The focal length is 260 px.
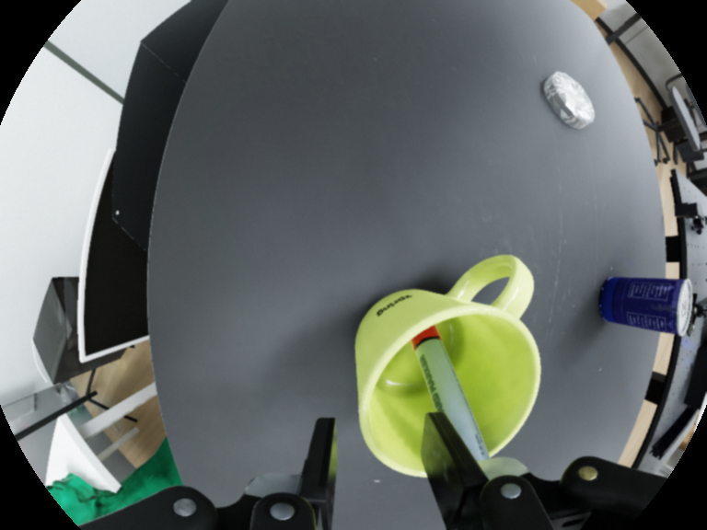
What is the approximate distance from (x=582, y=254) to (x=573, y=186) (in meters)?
0.071

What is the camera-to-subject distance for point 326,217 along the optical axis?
187 millimetres

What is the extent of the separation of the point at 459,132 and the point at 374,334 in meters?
0.181

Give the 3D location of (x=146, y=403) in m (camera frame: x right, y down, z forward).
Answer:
(-0.995, 0.667, 0.857)

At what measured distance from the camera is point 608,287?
0.183 metres

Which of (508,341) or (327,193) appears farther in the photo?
(327,193)

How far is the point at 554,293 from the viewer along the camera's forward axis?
192mm

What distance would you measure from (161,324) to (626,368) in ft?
1.780

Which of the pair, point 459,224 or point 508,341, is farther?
point 459,224

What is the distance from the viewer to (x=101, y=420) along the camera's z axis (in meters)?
0.312

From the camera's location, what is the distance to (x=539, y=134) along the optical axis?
0.194 metres

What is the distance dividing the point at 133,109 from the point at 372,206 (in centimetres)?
50.6

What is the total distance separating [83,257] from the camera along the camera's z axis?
335 mm

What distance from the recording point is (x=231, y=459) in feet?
0.590

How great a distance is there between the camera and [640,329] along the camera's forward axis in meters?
0.196

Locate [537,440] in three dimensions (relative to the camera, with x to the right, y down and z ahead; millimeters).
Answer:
(200, 191, 190)
